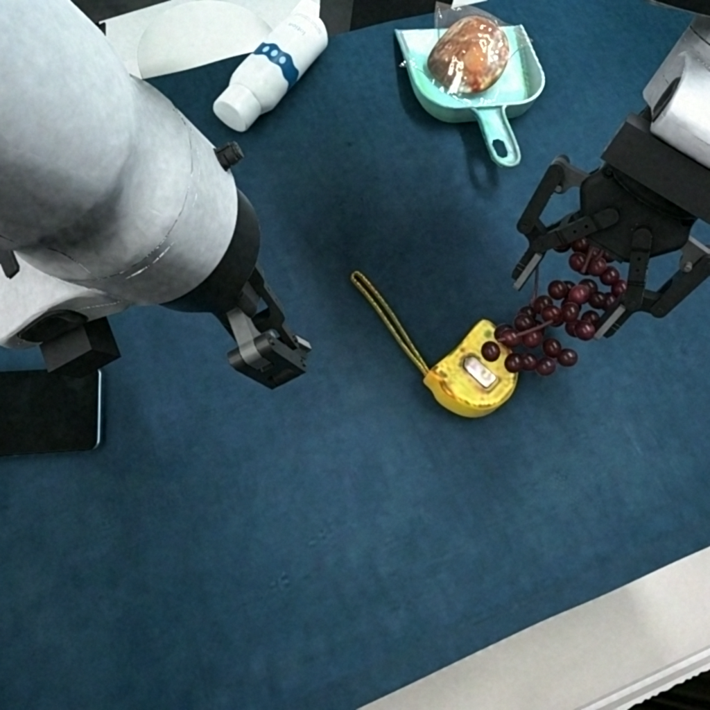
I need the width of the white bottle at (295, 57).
4.8 cm.
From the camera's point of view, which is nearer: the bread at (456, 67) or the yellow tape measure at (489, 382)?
The yellow tape measure.
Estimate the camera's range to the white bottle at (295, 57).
66.8 cm.
